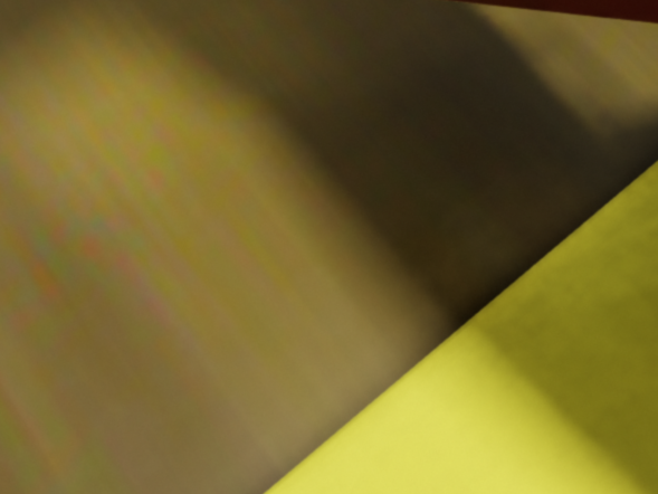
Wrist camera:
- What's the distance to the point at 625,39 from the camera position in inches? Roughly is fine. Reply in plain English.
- It's 8 inches away.
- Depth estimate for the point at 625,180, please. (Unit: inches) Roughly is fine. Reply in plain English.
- It's roughly 7 inches from the lens.
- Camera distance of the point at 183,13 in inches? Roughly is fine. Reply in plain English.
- It's roughly 8 inches from the lens.
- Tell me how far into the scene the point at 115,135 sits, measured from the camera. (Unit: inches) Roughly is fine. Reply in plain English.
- Approximately 8 inches.
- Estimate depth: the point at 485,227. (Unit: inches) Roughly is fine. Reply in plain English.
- The point at 485,227 sits about 7 inches away.
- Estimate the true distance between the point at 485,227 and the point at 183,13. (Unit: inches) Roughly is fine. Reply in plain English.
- 3 inches or so.
